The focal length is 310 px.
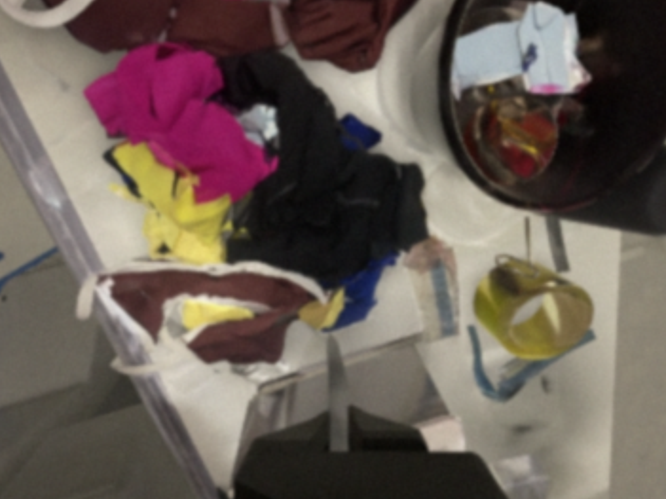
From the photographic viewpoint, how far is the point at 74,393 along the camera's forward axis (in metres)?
0.592

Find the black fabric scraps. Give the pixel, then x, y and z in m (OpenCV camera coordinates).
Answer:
(327, 234), at (-0.004, -0.013, 0.220)

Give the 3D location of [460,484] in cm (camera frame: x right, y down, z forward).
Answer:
(3.2, 5.9, 8.3)

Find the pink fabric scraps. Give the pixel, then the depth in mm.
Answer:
(177,80), 200 mm

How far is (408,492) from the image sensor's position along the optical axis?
83 mm

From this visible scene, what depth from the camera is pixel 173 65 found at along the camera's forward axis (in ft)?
0.653

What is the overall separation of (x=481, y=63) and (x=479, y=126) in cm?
4.3

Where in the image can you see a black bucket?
[655,65]

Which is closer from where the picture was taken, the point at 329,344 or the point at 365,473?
the point at 365,473

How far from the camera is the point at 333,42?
0.223 meters

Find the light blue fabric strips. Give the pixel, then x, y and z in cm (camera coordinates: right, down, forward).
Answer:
(473, 63), at (9.4, -12.6, 19.1)

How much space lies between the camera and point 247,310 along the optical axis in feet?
0.908

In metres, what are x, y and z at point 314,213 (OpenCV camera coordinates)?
(-0.013, -0.027, 0.219)

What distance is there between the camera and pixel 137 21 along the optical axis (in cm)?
20.2

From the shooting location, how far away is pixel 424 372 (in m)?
0.294

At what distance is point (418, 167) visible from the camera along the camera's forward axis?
0.268 m

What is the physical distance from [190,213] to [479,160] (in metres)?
0.201

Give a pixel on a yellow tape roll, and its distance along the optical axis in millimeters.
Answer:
(494, 291), 310 millimeters

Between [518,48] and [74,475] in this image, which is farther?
[74,475]

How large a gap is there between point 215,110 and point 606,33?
27.3 cm

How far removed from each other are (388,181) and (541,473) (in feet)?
1.484
